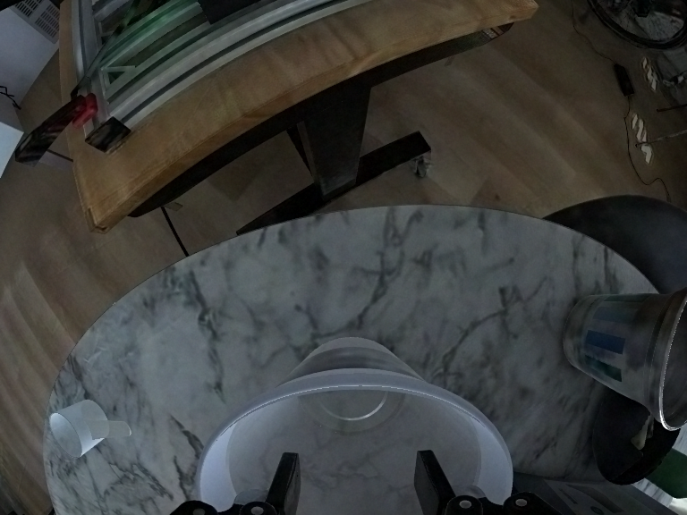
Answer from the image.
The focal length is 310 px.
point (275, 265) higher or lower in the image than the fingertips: higher
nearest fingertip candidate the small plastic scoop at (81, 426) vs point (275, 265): point (275, 265)
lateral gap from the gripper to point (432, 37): right: 9.0 cm
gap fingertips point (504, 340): 16.0 cm
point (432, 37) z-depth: 27.4 cm
